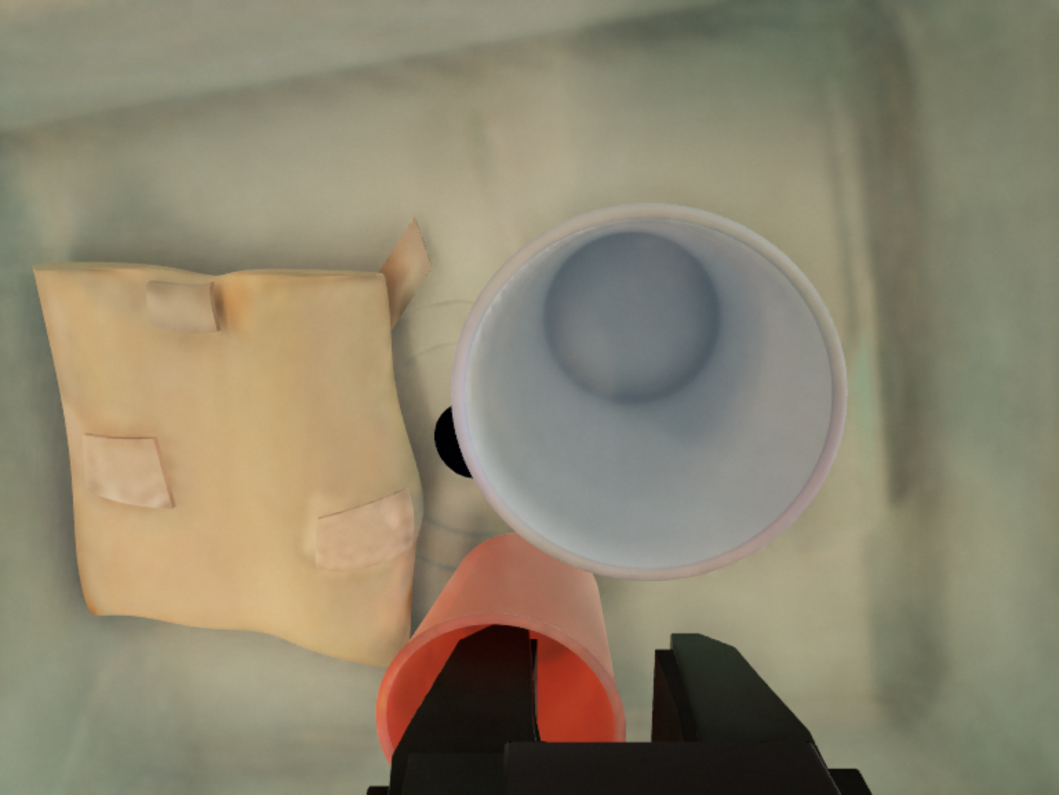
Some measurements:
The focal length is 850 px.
Q: The light blue cup seen at 610,352 — how wide is it in reality in cm? Return JSON.
A: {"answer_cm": 5.0}
